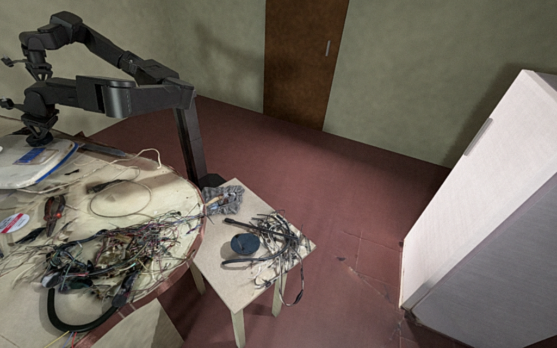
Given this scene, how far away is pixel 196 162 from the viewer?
153.7cm

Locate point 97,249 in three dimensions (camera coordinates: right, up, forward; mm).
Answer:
(-490, -204, 662)

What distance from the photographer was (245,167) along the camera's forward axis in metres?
2.671

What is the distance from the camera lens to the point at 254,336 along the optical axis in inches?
58.49

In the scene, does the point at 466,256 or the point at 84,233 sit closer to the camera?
the point at 84,233

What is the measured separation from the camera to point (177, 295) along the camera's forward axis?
163.5 centimetres

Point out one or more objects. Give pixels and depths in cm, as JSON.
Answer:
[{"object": "crumpled grey plastic packet", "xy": [224, 204], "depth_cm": 117.0}, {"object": "multicoloured wiring harness", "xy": [54, 275], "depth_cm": 58.3}, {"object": "dark blue-grey disc", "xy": [240, 243], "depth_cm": 97.0}]

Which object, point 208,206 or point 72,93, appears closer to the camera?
point 72,93

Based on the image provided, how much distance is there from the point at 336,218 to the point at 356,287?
62.0 cm

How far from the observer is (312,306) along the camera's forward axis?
64.42 inches

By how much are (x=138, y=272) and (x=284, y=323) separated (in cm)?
124.0

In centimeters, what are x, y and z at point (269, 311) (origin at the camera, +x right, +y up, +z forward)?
(-5.8, -89.8, 159.6)

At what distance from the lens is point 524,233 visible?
0.933 metres

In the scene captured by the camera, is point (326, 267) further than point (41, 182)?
Yes

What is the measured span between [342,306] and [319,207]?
0.868 meters

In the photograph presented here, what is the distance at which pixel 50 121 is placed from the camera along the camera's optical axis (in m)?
0.856

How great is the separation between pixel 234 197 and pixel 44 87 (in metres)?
0.784

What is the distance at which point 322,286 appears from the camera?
5.727 feet
